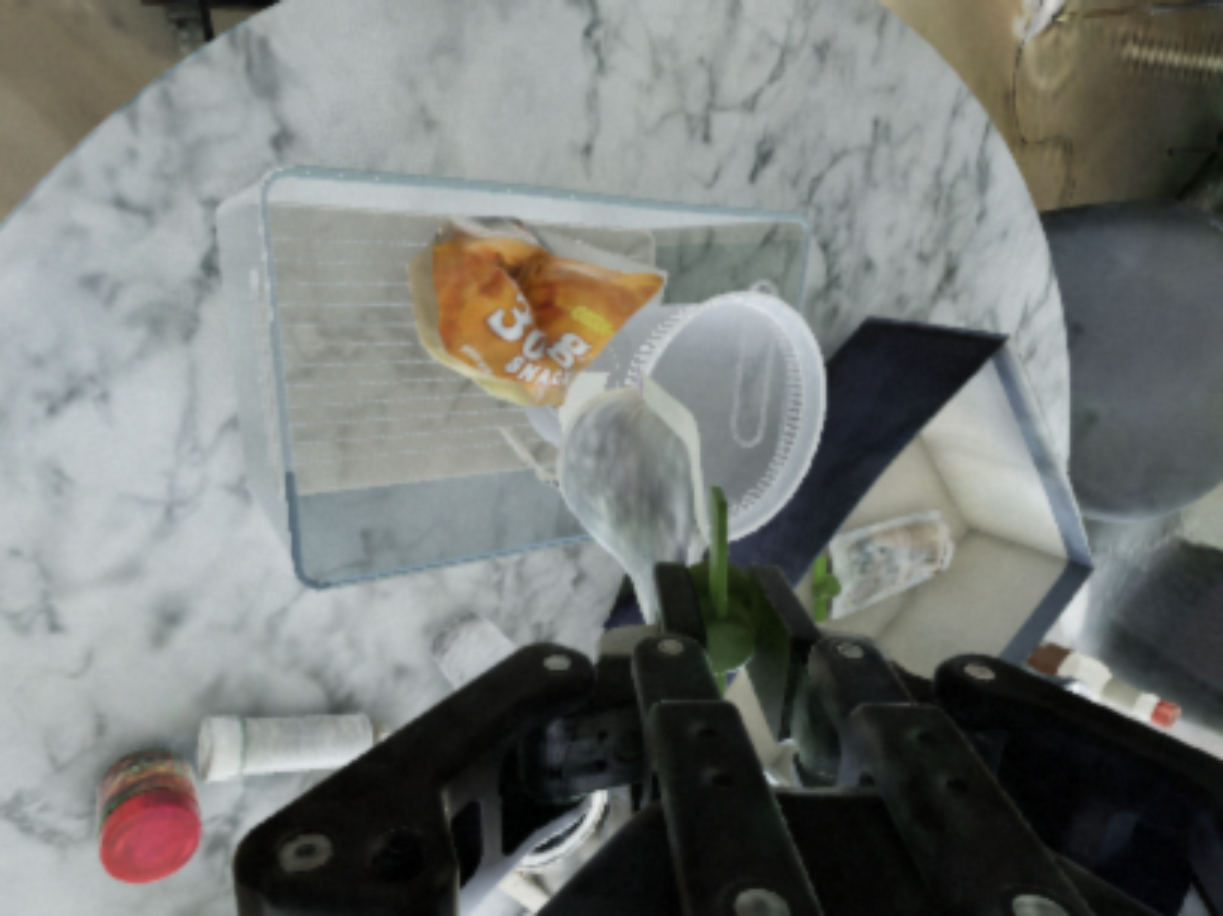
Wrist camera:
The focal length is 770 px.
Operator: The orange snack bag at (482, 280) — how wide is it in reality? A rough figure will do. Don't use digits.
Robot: four inches
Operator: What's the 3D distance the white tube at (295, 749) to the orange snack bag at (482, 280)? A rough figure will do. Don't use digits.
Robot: eleven inches
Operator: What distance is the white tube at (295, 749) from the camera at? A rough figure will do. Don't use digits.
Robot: seventeen inches
